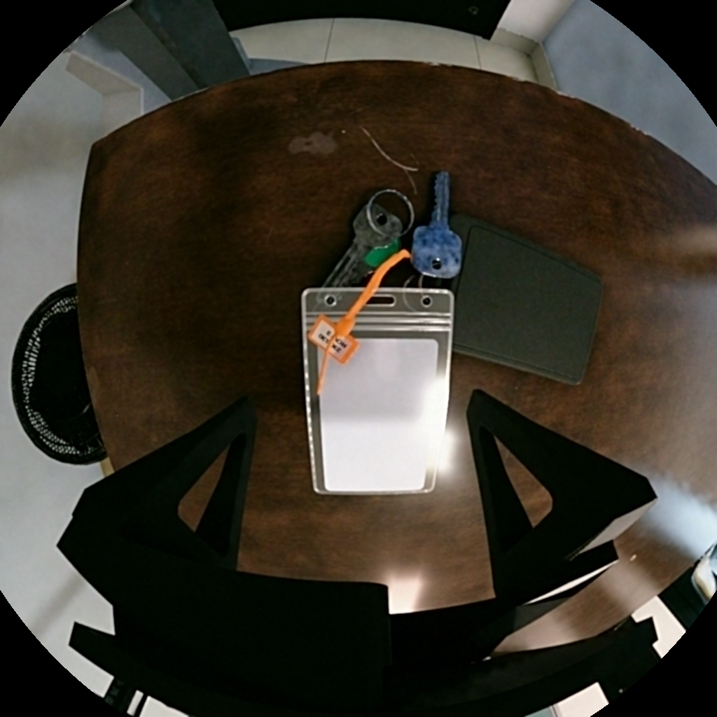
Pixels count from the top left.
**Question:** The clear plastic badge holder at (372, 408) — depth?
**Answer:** approx. 13.7 centimetres

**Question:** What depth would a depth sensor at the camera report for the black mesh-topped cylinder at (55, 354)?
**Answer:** approx. 27.7 centimetres

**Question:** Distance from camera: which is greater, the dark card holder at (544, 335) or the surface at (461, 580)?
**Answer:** the surface at (461, 580)

